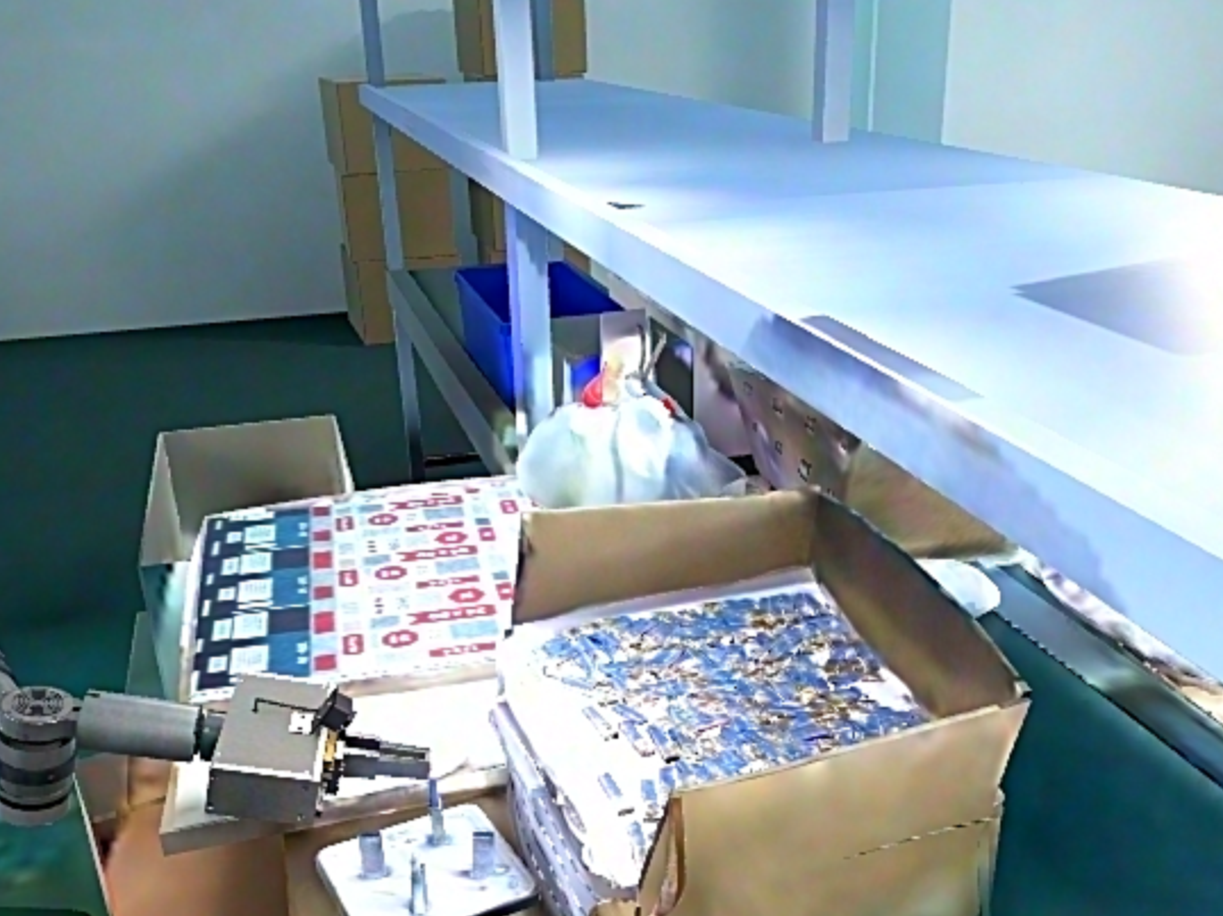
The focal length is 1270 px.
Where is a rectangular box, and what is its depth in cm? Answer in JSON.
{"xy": [167, 837], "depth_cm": 111.2}
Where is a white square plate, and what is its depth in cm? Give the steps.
Location: (451, 892)
Opposite edges: (342, 915), (506, 842)
Size in the image = sqrt((506 - 342)**2 + (915 - 842)**2) = 180 px
Real size ~ 15.4 cm
Distance from the camera = focal length * real size / size in the image = 1270 * 15.4 / 180 = 108.7 cm
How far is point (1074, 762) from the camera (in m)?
1.250
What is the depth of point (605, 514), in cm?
114.7
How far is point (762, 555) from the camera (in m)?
1.214
